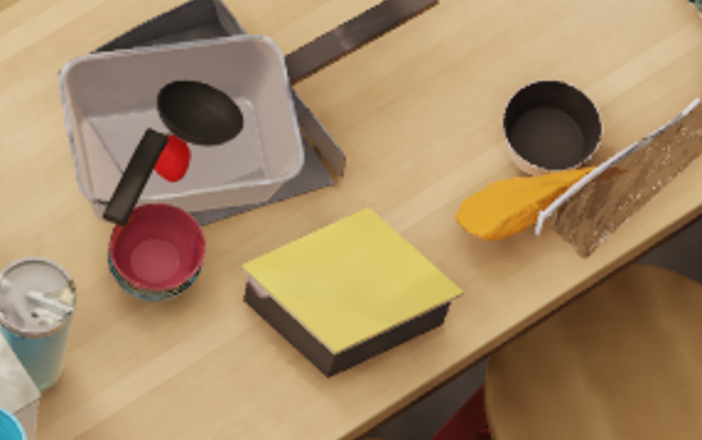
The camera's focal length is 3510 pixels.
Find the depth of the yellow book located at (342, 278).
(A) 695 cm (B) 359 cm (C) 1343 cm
(B) 359 cm
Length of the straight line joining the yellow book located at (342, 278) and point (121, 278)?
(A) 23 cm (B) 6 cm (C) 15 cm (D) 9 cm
(A) 23 cm
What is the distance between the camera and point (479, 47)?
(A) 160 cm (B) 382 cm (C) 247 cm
(B) 382 cm
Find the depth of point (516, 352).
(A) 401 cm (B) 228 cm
(A) 401 cm
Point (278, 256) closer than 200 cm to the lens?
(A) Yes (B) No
(B) No
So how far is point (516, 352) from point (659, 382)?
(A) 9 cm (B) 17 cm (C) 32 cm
(B) 17 cm
